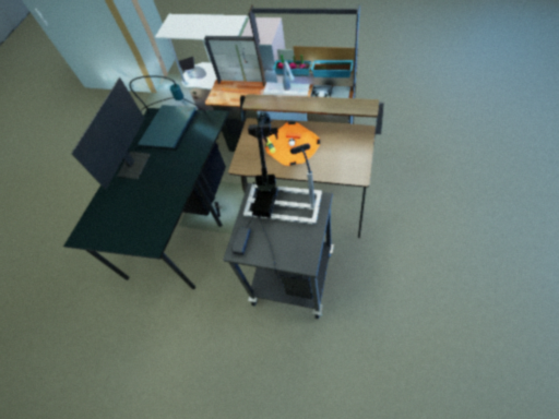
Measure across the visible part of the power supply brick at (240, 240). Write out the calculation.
Physical size ≈ 14.4 cm
Edge pixels: (237, 254), (245, 227)
Size in pixels = √((245 − 237)² + (254 − 227)²) = 28 px
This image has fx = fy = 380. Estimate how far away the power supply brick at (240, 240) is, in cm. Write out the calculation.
Depth = focal length × physical size ÷ size in pixels = 380 × 14.4 ÷ 28 = 195.4 cm
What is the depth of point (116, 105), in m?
2.129
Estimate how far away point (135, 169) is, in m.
2.353
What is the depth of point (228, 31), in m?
2.576
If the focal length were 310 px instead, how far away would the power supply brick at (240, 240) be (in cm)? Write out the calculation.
Depth = focal length × physical size ÷ size in pixels = 310 × 14.4 ÷ 28 = 159.4 cm
